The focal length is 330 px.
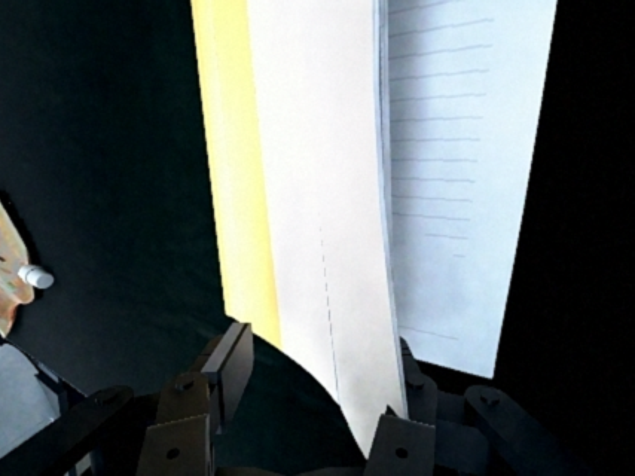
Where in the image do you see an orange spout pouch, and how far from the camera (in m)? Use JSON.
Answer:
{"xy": [2, 262], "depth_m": 0.326}

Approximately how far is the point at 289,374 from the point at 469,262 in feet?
0.437

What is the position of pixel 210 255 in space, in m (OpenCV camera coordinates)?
(-0.069, 0.011, 0.215)

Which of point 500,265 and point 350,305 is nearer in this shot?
point 350,305

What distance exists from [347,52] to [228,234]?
0.141m

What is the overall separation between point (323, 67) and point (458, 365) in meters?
0.139

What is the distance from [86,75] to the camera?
8.90 inches

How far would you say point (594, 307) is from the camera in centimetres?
12.2

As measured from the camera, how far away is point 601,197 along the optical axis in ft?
0.370

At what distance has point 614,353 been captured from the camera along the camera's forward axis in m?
0.123

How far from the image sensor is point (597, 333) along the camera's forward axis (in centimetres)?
12.4

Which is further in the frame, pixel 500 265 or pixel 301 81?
pixel 500 265

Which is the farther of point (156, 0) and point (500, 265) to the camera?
point (156, 0)

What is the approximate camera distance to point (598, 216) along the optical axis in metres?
0.115

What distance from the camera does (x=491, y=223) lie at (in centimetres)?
12.9

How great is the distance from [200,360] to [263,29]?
119 mm

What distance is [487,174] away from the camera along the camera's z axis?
126 millimetres

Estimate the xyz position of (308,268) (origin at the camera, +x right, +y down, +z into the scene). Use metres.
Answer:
(-0.003, 0.012, 0.130)
